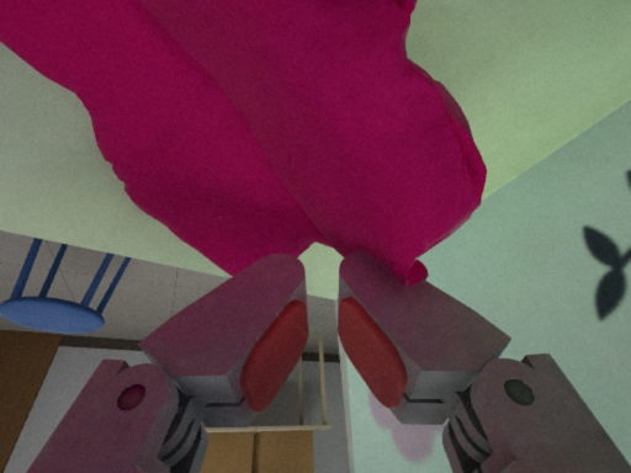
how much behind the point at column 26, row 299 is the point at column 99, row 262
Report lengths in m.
About 0.659 m
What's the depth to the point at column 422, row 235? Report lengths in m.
About 0.076 m
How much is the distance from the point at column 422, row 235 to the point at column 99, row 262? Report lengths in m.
About 1.991 m
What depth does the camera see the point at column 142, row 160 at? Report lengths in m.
About 0.171 m
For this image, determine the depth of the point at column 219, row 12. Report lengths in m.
About 0.066 m
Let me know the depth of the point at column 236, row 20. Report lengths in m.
About 0.064 m
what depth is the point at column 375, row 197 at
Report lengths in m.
About 0.079 m
